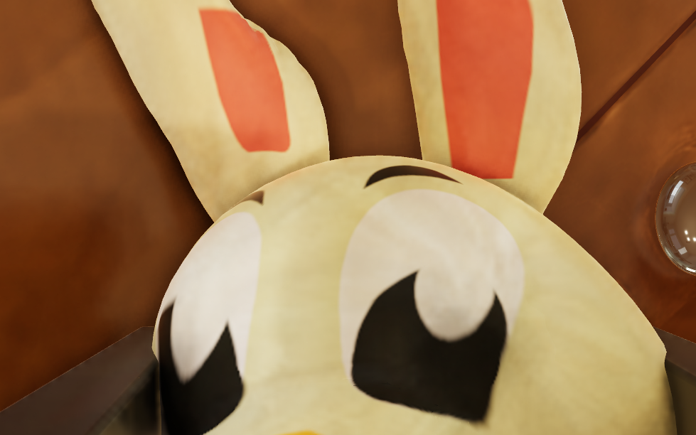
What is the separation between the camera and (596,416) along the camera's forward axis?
0.09 meters

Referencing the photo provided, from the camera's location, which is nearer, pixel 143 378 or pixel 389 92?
pixel 143 378

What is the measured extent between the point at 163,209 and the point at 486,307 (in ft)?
0.20

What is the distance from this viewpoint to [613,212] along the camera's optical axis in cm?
15.6

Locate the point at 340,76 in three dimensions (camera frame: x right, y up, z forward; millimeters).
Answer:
(-1, 22, 141)

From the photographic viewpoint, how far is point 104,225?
0.416 ft

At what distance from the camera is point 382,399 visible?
80 millimetres

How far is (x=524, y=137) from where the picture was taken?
10.6 centimetres

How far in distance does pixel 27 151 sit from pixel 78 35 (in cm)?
1.8

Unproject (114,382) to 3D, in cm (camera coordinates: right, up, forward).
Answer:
(-2.2, -1.6, 8.6)

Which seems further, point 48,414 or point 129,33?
point 129,33

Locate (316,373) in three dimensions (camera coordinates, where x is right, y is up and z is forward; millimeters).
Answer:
(-3, -14, 84)

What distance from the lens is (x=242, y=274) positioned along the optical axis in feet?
0.29

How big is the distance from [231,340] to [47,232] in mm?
48

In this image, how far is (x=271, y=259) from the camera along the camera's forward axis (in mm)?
90

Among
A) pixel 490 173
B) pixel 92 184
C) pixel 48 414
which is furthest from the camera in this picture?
pixel 92 184

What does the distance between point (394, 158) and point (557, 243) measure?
0.02 m

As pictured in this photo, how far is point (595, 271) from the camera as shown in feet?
0.31

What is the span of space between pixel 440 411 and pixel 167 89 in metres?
0.06

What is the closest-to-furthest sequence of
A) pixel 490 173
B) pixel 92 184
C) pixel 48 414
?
pixel 48 414, pixel 490 173, pixel 92 184

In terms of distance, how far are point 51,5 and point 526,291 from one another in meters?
0.08

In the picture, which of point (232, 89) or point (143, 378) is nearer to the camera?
point (143, 378)

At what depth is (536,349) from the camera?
3.27 inches
